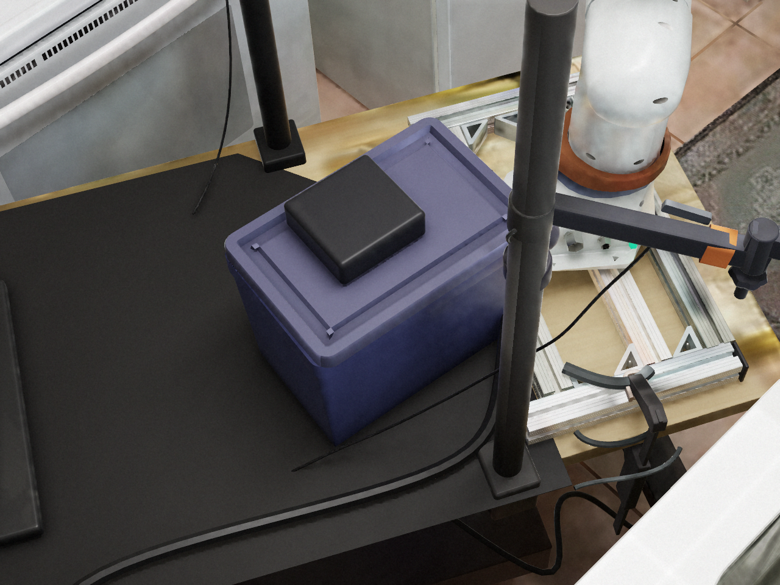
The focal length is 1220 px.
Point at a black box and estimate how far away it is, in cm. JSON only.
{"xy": [372, 210], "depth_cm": 131.0}
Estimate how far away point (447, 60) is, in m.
2.263
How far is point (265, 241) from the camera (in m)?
1.349
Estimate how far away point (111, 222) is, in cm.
165.3
